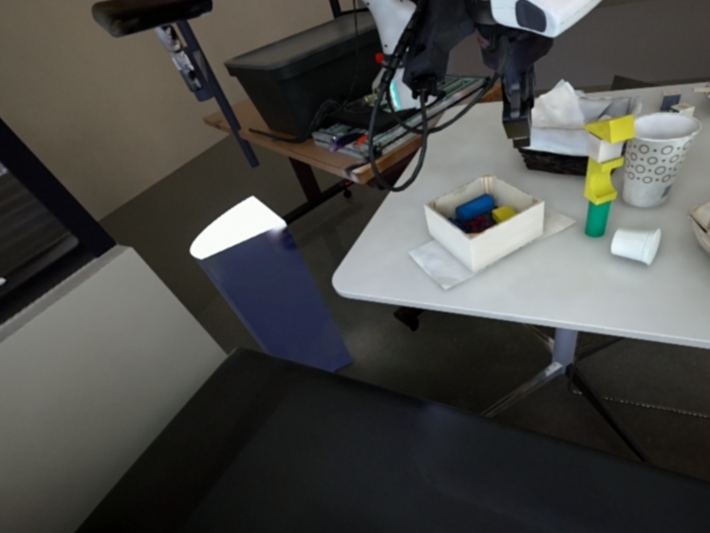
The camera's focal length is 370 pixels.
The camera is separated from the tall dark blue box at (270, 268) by 1042 mm.
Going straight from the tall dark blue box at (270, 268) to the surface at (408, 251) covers 532 mm.
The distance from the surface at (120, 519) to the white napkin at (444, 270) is 730 mm.
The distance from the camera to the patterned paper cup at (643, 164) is 484 mm.
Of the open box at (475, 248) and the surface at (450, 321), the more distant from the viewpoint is the surface at (450, 321).
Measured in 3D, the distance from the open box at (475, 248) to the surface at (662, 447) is 895 mm.
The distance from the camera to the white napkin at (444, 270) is 550 mm.
